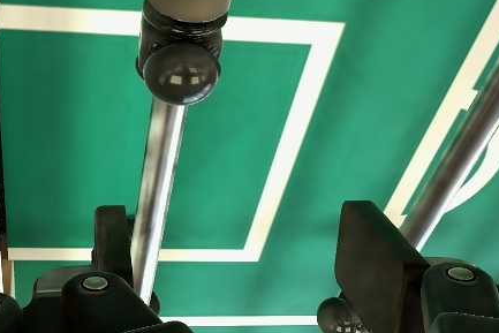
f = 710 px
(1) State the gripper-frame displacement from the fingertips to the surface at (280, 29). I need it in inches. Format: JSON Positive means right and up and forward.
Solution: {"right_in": 2.6, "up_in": 0.5, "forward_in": 8.6}
